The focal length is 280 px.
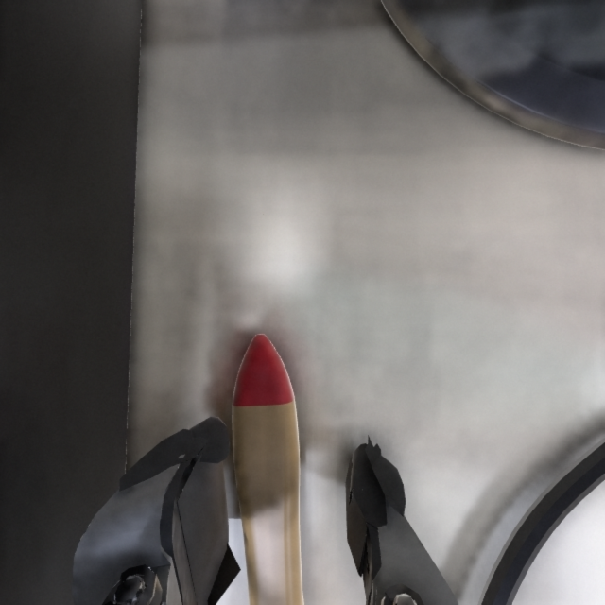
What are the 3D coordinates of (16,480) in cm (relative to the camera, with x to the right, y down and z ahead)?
(-7.7, 4.8, 7.6)

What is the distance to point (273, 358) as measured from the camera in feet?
0.343

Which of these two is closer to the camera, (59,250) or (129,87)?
(59,250)

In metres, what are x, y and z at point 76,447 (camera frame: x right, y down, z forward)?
(-0.075, 0.048, 0.094)

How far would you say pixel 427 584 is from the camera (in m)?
0.068

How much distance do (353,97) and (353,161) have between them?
2.7cm

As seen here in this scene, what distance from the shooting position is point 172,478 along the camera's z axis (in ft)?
0.230

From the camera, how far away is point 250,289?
0.118 meters

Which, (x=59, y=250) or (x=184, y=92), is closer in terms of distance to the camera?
(x=59, y=250)

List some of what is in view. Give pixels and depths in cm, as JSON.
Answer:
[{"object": "long black cable", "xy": [508, 585], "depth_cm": 9.5}, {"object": "paint brush", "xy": [265, 496], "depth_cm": 9.9}]

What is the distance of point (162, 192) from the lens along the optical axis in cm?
12.2

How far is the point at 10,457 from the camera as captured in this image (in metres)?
0.075

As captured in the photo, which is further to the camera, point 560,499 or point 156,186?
point 156,186

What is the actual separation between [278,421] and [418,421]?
5.5cm

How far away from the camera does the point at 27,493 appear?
79 mm

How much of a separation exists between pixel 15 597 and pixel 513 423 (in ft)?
0.540

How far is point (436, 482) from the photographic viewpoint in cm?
11.0

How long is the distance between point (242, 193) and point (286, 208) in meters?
0.020
